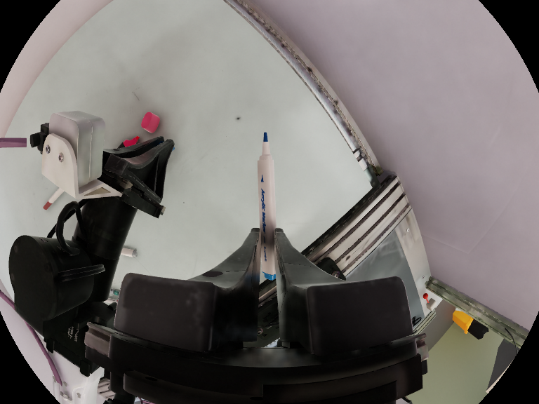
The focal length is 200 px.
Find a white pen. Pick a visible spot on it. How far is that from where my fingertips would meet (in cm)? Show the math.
Where the fingertips would meet: at (268, 224), depth ≈ 14.1 cm
White pen: at (262, 171), depth ≈ 14.0 cm
Ahead = object depth - fingertip depth = 14.0 - 14.1 = -0.1 cm
Right of the fingertips ≈ -0.4 cm
Down from the fingertips ≈ -3.7 cm
Total distance = √(ahead² + right² + down²) = √((-0.1)² + (-0.4)² + (-3.7)²) = 3.7 cm
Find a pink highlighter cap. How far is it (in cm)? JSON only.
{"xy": [146, 123], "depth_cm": 23.3}
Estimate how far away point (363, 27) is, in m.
0.180
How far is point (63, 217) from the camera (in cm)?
7.9
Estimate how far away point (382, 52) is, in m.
0.192
